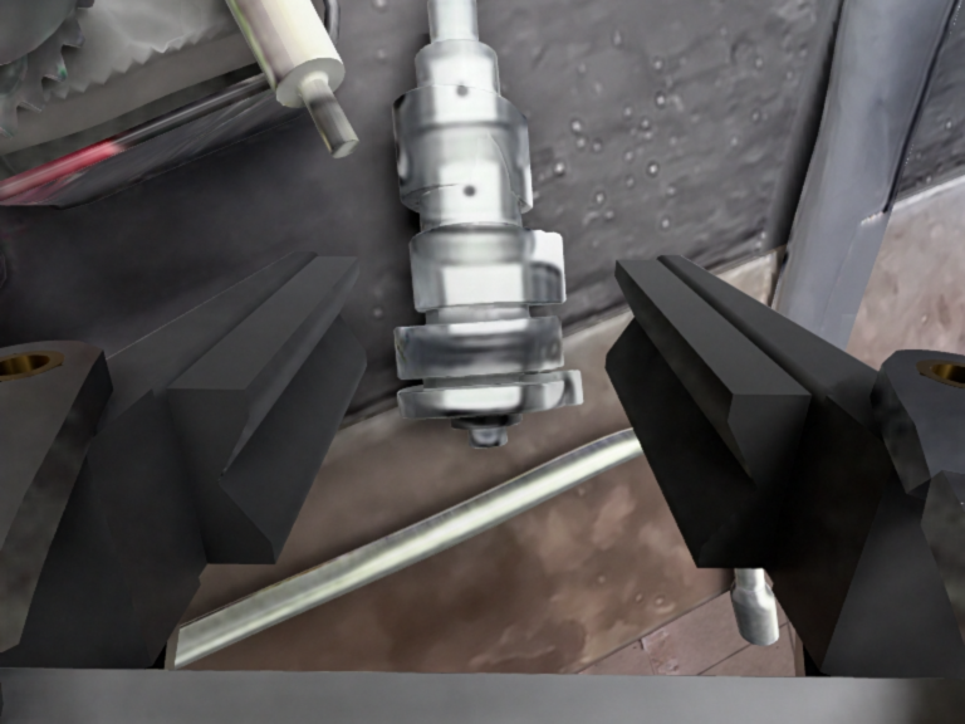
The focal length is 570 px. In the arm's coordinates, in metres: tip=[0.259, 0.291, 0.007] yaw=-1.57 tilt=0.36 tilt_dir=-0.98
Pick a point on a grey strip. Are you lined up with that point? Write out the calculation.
Grey strip: pixel (860, 148)
Spot straight below the gripper: (478, 307)
Offset right in the image ≈ 0.118 m
Offset up in the image ≈ 0.040 m
Image right, in the arm's axes = (cos(yaw), sin(yaw)) = (cos(-1.57), sin(-1.57)) = (0.001, -1.000)
Image up, in the arm's axes = (-sin(yaw), cos(yaw)) = (1.000, 0.001)
Move = offset right × image right + offset up × image up = 0.118 × (0.001, -1.000) + 0.040 × (1.000, 0.001) = (0.040, -0.118) m
Target = tip + move = (0.259, 0.291) + (0.040, -0.118) = (0.299, 0.173) m
Length of the move = √(0.040² + (-0.118)²) = 0.125 m
Lined up (within 0.02 m)? 0.125 ≥ 0.02, so no
